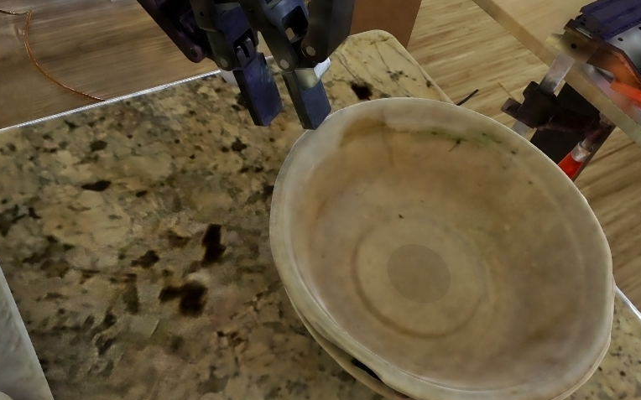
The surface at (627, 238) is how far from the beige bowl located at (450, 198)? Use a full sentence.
Going straight from the beige bowl located at (450, 198) to the surface at (627, 238) covers 141.1 centimetres.
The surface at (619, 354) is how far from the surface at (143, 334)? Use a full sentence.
Going straight from the surface at (143, 334) to the surface at (619, 354) covers 30.2 centimetres.
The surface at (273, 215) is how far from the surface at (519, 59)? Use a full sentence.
Going straight from the surface at (519, 59) to the surface at (273, 215) covers 188.0 centimetres.
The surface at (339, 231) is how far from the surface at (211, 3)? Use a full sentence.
Going straight from the surface at (211, 3) to the surface at (339, 231) covers 16.6 centimetres.
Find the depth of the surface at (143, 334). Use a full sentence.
Measured from the camera, the surface at (143, 334) is 36.6 centimetres away.
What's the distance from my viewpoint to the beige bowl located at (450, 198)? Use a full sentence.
The beige bowl located at (450, 198) is at a depth of 43.0 centimetres.
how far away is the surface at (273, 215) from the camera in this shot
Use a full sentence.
The surface at (273, 215) is at a depth of 33.3 centimetres.
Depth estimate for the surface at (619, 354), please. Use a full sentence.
Looking through the camera, the surface at (619, 354) is about 39.6 centimetres away.
